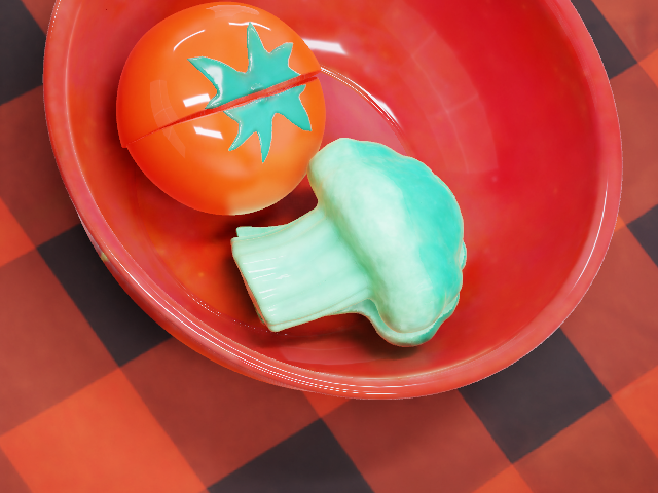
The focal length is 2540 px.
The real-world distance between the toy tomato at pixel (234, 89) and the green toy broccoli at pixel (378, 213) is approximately 5.1 cm.
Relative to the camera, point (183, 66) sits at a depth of 67.2 cm.
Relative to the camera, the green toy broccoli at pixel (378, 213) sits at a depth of 66.8 cm.
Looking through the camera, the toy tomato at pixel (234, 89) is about 67.4 cm away.
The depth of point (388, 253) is 66.8 cm.
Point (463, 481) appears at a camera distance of 70.5 cm.
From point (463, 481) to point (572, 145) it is 9.8 cm.
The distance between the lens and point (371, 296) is 68.3 cm.
